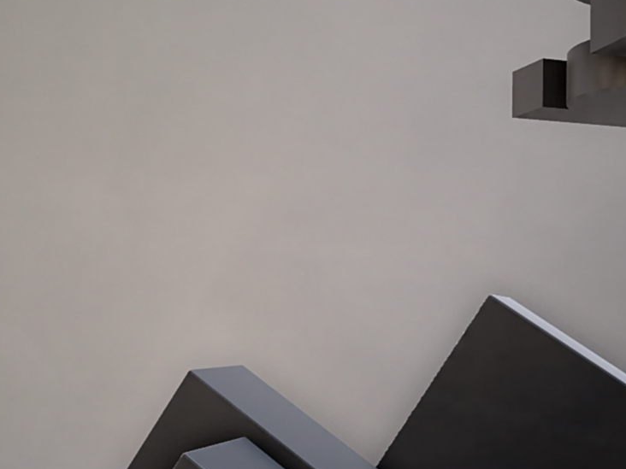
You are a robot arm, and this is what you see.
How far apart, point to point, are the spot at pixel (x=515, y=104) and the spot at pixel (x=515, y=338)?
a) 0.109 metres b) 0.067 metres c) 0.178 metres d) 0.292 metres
b

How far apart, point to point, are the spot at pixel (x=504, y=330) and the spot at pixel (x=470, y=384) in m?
0.009 metres

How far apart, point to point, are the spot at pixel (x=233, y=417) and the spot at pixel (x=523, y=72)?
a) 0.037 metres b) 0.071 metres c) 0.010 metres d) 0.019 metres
b

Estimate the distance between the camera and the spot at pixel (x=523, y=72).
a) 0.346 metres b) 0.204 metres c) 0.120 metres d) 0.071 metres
d

